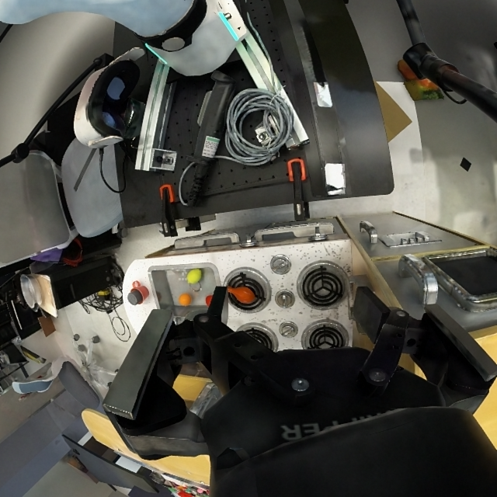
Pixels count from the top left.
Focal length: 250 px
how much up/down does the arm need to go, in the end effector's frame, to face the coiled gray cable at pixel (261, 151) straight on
Up by 11.2 cm.
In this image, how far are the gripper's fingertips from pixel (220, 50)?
Approx. 41.5 cm.
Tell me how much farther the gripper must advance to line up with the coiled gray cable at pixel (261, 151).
Approx. 24.8 cm.
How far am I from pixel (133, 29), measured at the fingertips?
Approx. 39.3 cm.
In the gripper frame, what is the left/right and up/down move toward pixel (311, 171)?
Right by 7.7 cm, up by 8.4 cm.
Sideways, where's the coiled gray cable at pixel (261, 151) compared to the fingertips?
Left by 1.3 cm.
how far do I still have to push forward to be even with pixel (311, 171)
Approx. 28.9 cm.
